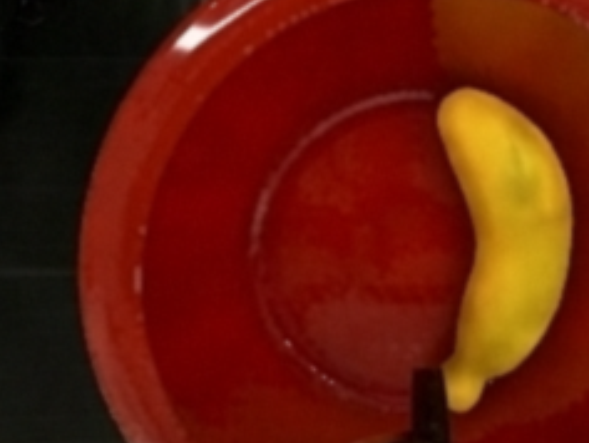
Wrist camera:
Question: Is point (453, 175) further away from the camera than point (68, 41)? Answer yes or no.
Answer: No

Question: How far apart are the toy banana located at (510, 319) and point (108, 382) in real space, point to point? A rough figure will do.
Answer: 11 cm

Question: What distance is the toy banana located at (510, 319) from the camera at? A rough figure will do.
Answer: 21 cm

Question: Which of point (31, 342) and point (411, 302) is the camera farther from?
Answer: Point (31, 342)

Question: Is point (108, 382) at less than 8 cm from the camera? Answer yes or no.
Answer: No

